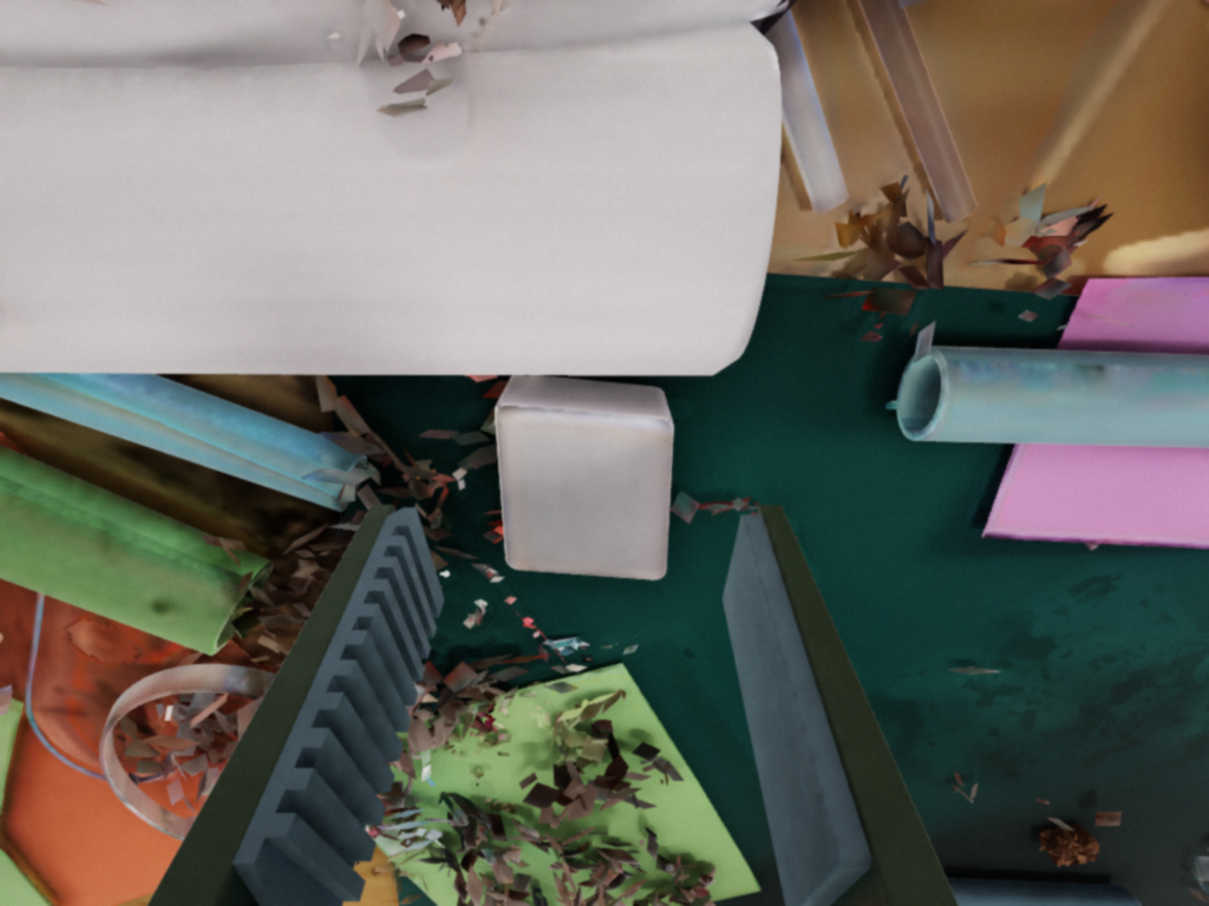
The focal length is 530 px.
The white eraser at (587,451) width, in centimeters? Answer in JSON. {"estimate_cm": 3.7}
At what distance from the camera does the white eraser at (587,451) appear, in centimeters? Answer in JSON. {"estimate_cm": 11.3}
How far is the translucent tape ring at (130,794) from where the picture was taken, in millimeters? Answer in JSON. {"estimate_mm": 182}
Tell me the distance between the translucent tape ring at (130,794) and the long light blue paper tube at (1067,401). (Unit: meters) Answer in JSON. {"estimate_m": 0.297}
